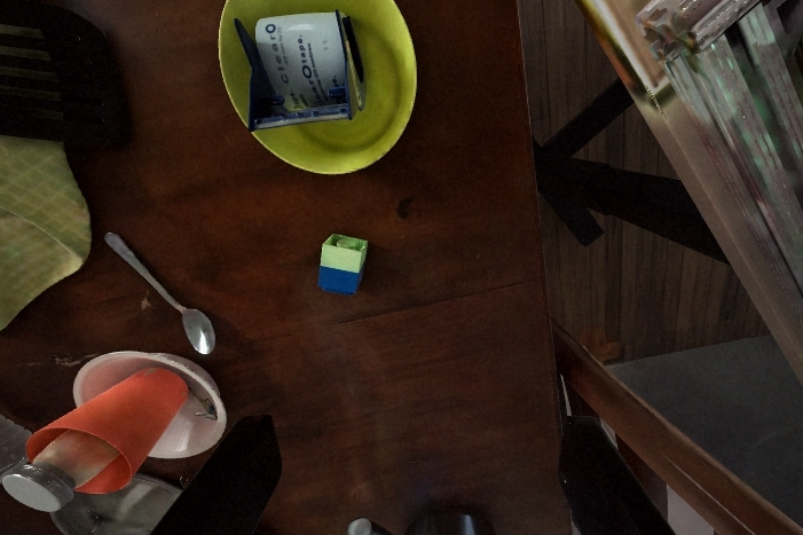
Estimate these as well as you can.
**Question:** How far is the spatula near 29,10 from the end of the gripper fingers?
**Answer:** 338 mm

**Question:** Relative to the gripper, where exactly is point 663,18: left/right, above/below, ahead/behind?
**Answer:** right 155 mm, up 161 mm and forward 168 mm

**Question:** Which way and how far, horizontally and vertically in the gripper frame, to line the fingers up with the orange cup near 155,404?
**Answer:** left 254 mm and down 142 mm

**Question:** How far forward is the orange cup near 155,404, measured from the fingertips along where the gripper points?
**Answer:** 160 mm

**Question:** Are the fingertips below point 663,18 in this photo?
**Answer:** yes

